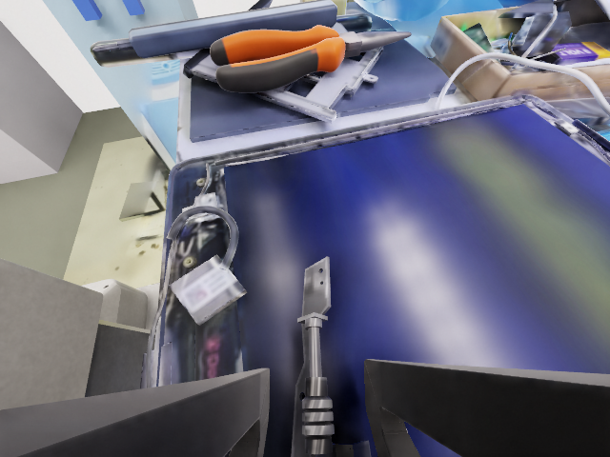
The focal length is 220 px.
(1) Checking: how far is the silver metal hinge bracket at (310, 383) from the orange needle nose pliers at (235, 67), in centimeters?
Solution: ~18.5 centimetres
(2) Work out how far the silver metal hinge bracket at (310, 383) is from the camera's viewpoint. (Unit: centimeters)
Solution: ~6.5 centimetres
(3) At what distance from the camera does the grey drive bracket at (320, 99) appear, in centimeters?
Solution: ~16.9 centimetres
(4) Depth of the orange needle nose pliers at (235, 67) from the viewer, in centimeters?
Solution: ~15.4 centimetres
(5) What is the distance between the grey drive bracket at (320, 99) and the spot at (11, 327), measured point to point, in centimeters?
Solution: ~29.9 centimetres
(6) How far do you reckon the spot at (487, 45) is from the spot at (439, 452), in centimeters?
Solution: ~28.1 centimetres
(7) What is the depth value of the spot at (425, 318), in centimeters?
Solution: ~8.7 centimetres
